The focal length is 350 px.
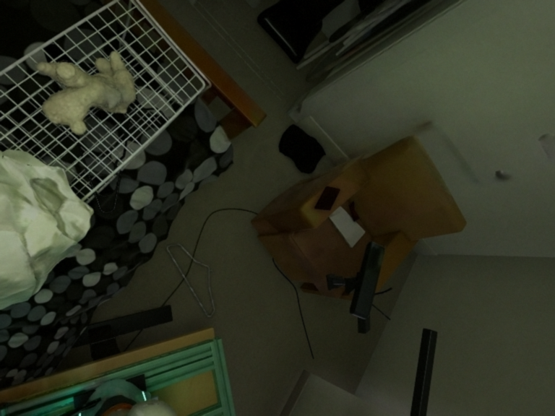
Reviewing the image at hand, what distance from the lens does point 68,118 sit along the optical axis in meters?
0.612

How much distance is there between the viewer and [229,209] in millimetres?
2030

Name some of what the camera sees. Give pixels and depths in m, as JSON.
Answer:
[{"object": "wire shelf", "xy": [3, 71], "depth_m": 0.627}, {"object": "dark brown slab", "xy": [324, 200], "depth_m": 1.581}, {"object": "white flat rectangle", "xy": [347, 222], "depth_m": 1.877}, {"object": "cream stuffed animal", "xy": [110, 93], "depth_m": 0.638}]

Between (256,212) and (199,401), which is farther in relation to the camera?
(256,212)

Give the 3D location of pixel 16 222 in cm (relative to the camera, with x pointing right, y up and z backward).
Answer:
(-41.8, -2.3, -56.1)

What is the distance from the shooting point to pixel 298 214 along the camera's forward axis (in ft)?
5.252

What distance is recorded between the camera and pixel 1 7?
35.75 inches

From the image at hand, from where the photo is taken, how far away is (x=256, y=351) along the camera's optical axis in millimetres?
2025

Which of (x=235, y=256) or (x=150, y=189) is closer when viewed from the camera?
(x=150, y=189)

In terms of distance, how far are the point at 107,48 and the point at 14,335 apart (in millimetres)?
853

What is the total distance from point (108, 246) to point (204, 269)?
90.6cm

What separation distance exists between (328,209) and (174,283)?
35.45 inches

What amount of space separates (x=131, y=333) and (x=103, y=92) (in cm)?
141.4

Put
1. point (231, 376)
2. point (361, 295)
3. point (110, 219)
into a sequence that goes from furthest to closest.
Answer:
1. point (231, 376)
2. point (110, 219)
3. point (361, 295)

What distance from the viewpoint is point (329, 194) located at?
159.7 cm

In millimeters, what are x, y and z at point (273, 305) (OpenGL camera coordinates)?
(-24, -587, -2114)

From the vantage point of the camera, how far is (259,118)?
113.1 cm

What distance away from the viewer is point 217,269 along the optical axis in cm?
196.1
